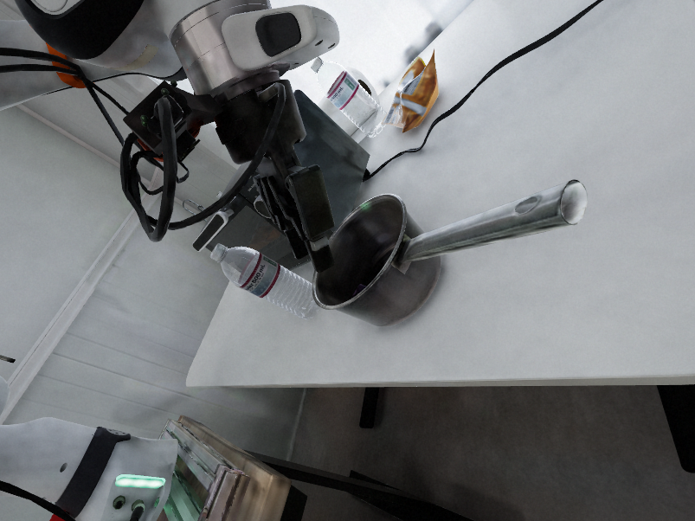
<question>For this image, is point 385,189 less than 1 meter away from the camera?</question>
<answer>yes</answer>
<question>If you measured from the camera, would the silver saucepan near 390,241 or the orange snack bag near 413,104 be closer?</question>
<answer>That's the silver saucepan.</answer>
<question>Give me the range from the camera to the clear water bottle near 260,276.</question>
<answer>I'd estimate 0.459 meters.</answer>
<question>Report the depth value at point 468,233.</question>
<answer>Around 0.216 meters.</answer>
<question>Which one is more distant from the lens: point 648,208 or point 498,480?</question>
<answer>My answer is point 498,480.</answer>
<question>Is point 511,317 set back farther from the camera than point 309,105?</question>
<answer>no</answer>
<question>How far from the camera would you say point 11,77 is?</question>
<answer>Roughly 0.308 meters from the viewpoint.</answer>
